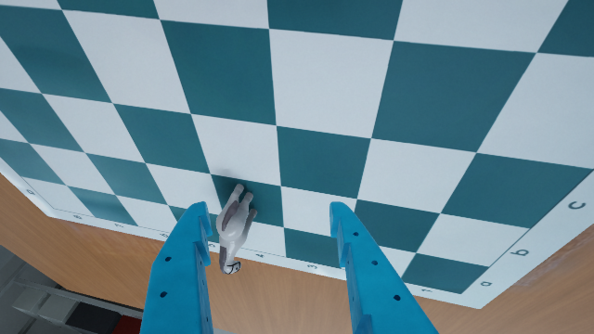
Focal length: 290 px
Input: I want to know how far the grey toy horse near column 234, row 221 is from the camera. In inches, please. Leave out the unit.
Output: 8.1
Input: I want to know how far point column 116, row 289 is from the camera. In inches, please. Leave out the unit.
Output: 22.2
Input: I want to know how far point column 534, row 94 is from the camera. In inches, please. Leave out the unit.
Output: 5.2
Input: I want to know how far point column 297, row 328 is from the camera. In inches, please. Leave out the unit.
Output: 19.1
Input: I want to know how far point column 535, row 285 is from the camera. In inches, please. Leave out the unit.
Output: 9.5
Input: I want to know how far point column 433, row 71 is from the camera. In inches, please. Leave out the unit.
Output: 5.3
